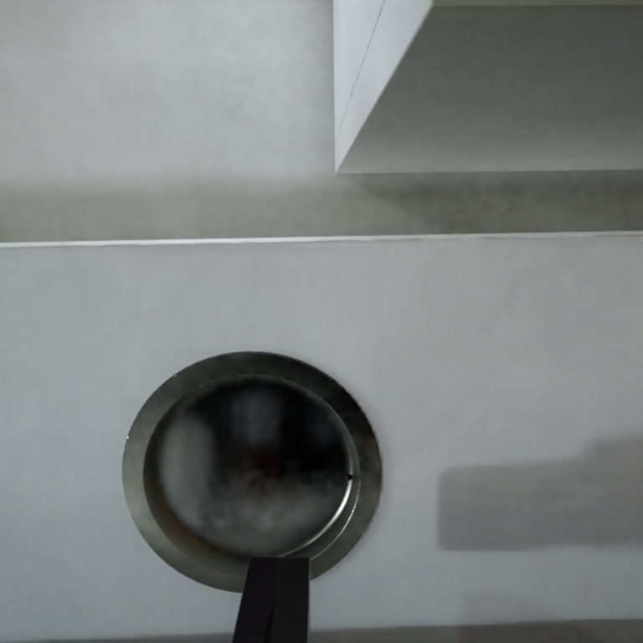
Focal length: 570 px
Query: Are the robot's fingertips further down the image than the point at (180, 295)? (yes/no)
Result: Yes.
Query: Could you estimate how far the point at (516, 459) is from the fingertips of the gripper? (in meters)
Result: The fingertips are 0.066m from the point at (516, 459).
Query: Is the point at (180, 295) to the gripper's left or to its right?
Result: Should be left.
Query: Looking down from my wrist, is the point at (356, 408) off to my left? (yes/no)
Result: No.
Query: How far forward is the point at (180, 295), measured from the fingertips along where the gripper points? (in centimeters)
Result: 3.1cm more.
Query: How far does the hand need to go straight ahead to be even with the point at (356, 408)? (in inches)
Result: 1.2in or so.
